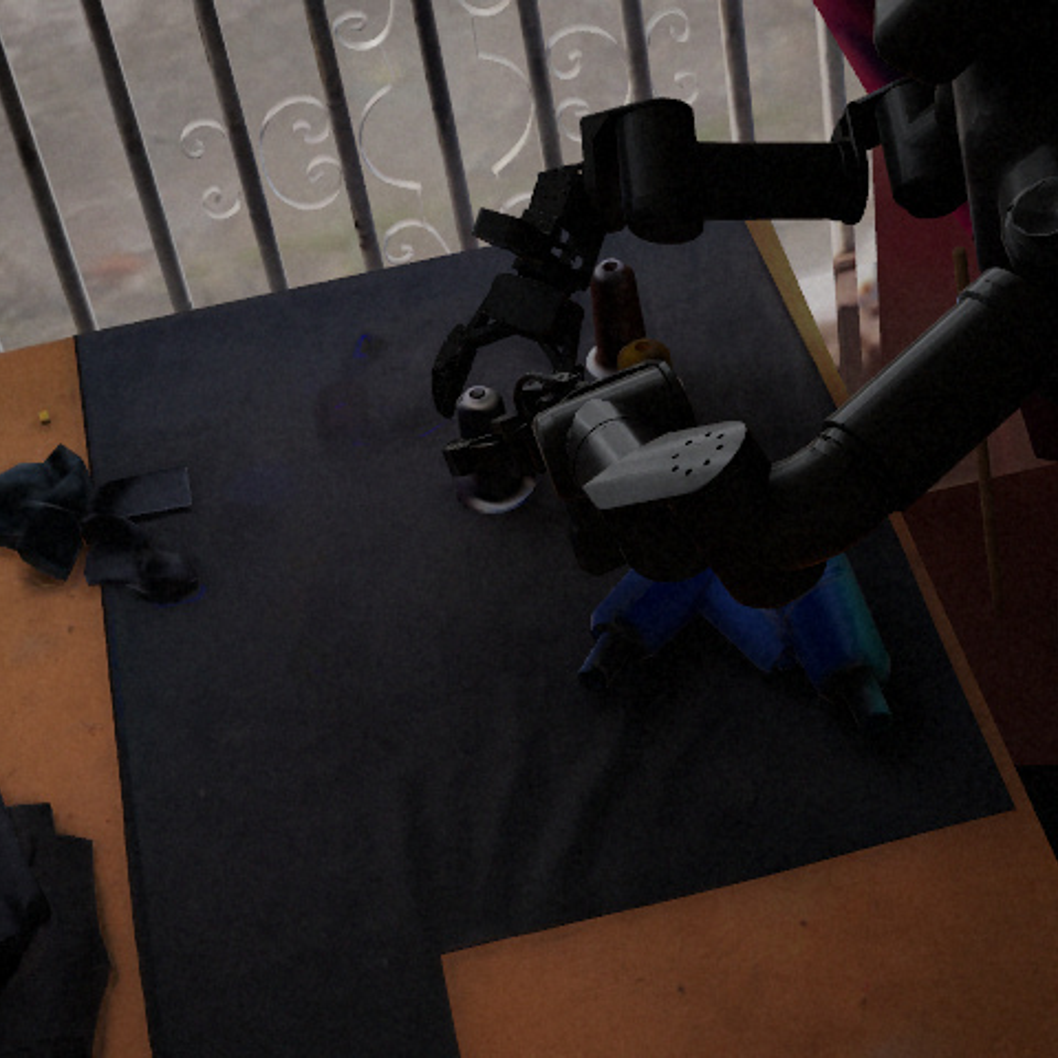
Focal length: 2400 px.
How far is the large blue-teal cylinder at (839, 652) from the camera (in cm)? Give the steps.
True size ≈ 7.2 cm
Edge pixels: (804, 669), (879, 634)
Size in the image = √((879 − 804)² + (669 − 634)²) = 83 px
Distance from the camera = focal length × true size ÷ size in the image = 2400 × 7.2 ÷ 83 = 208.2 cm
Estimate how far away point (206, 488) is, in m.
2.437
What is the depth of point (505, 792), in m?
2.086
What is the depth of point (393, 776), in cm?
211.7
